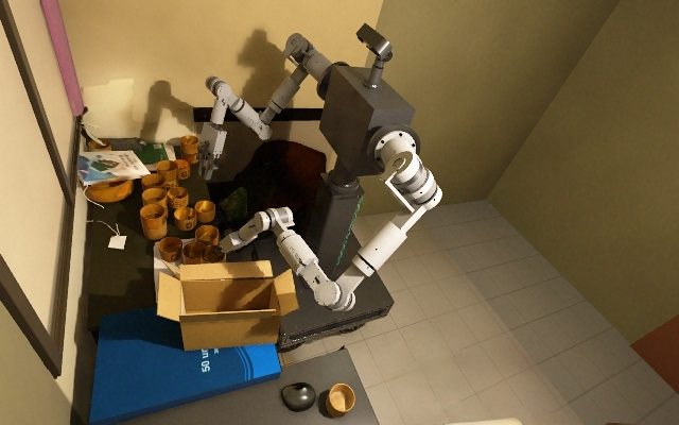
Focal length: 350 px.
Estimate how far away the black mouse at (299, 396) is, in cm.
105.0
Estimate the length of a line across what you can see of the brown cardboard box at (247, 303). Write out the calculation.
Real size ≈ 37.5 cm
Edge pixels: (157, 309), (298, 301)
Size in pixels = √((298 - 157)² + (309 - 301)²) = 141 px
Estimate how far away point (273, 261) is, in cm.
183.9
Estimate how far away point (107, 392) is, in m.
0.928
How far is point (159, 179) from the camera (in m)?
1.502
